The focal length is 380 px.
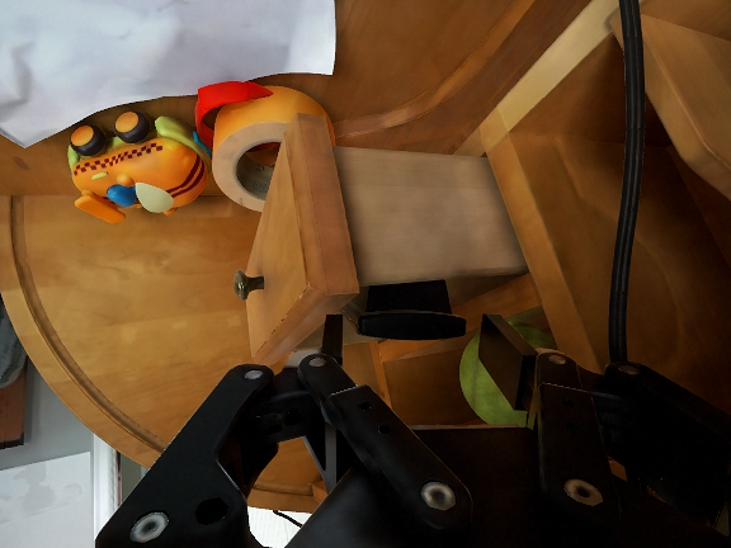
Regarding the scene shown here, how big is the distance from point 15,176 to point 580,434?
1.657 ft

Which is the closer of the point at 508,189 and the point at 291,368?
the point at 291,368

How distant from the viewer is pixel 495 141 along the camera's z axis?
0.207 meters

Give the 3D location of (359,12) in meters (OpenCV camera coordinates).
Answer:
(-0.005, -0.199, 0.289)

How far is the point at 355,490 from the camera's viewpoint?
7.4cm

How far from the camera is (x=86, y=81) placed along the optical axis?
28.6 centimetres

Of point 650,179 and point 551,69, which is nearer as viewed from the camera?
point 551,69

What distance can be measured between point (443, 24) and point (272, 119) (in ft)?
0.531

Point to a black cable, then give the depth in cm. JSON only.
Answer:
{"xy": [614, 343], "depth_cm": 13.7}

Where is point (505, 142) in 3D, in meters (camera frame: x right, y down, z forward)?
(0.073, -0.068, 0.200)

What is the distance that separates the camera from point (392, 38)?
31.8cm

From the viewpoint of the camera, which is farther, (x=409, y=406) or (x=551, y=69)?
(x=409, y=406)

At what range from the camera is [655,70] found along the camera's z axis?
0.135 metres

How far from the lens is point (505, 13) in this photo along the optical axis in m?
0.317

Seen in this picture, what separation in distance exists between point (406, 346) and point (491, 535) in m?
0.248

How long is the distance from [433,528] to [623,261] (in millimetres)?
120

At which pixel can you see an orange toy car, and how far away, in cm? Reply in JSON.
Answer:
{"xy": [149, 178], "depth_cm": 32.9}

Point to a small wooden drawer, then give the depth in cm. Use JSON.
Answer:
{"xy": [364, 207], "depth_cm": 17.3}

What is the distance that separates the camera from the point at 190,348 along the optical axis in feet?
1.330

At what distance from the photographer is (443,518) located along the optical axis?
0.203ft
